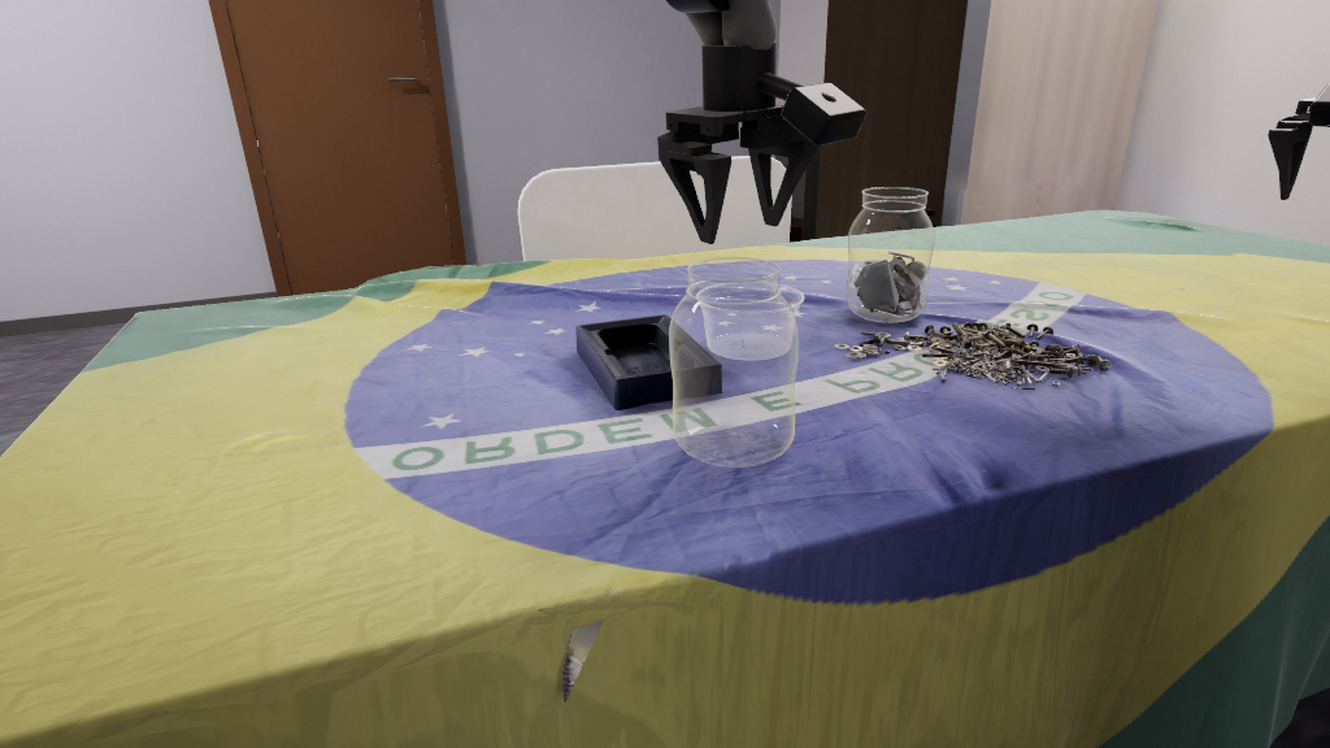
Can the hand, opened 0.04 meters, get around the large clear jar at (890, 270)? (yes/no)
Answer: no
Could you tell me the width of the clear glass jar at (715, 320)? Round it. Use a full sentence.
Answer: The true width of the clear glass jar at (715, 320) is 0.10 meters.
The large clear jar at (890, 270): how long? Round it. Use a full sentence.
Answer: The span of the large clear jar at (890, 270) along its longest direction is 0.18 meters.
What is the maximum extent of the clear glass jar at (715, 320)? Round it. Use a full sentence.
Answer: The longest measurement of the clear glass jar at (715, 320) is around 0.18 meters.
